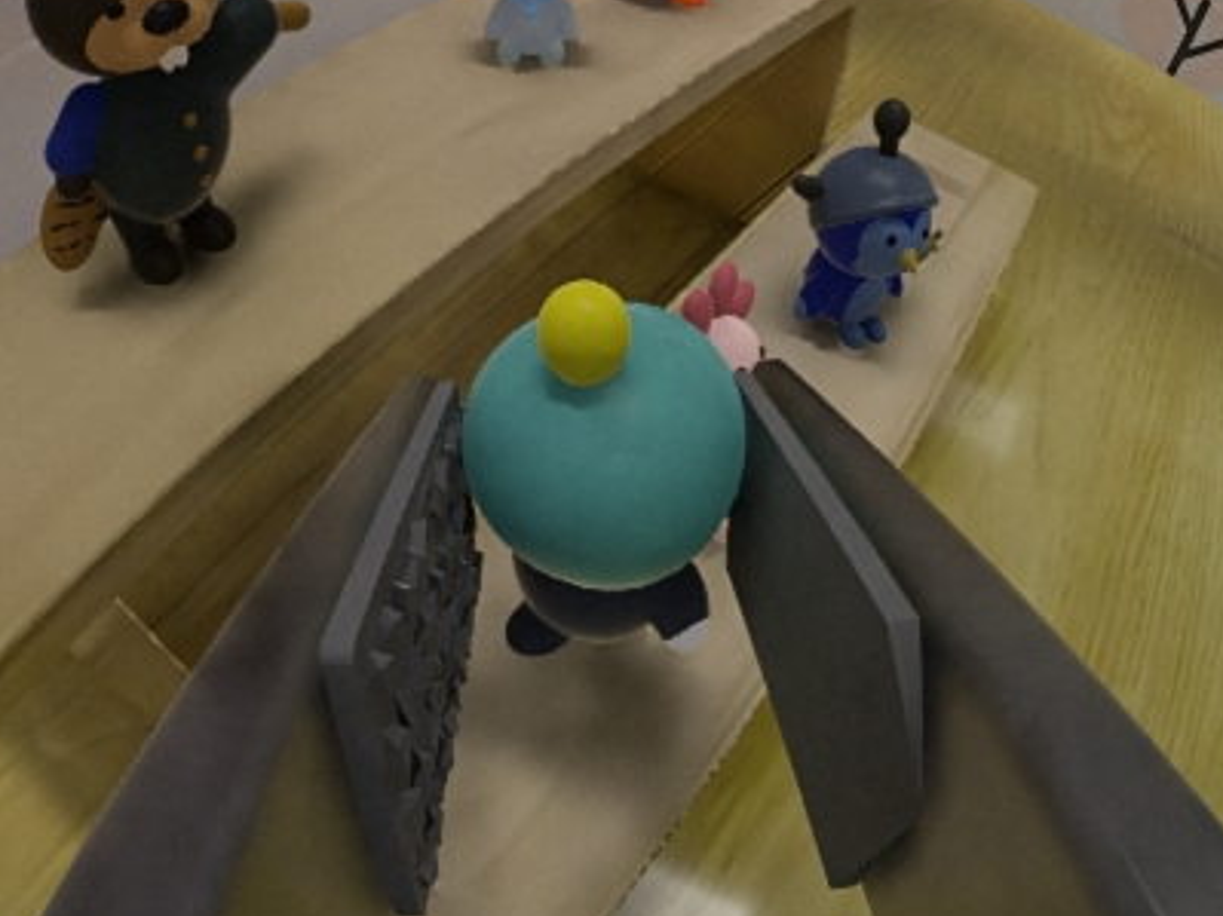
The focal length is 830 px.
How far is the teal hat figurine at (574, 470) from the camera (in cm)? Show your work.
Actual size ≈ 2.6 cm
Edges: (466, 470), (741, 470)
Size in the image = 741 - 466 = 275 px
Depth = focal length × actual size / size in the image = 830 × 2.6 / 275 = 7.8 cm
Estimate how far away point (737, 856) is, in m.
0.165
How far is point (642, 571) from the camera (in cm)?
7.8
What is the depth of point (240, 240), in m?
0.110
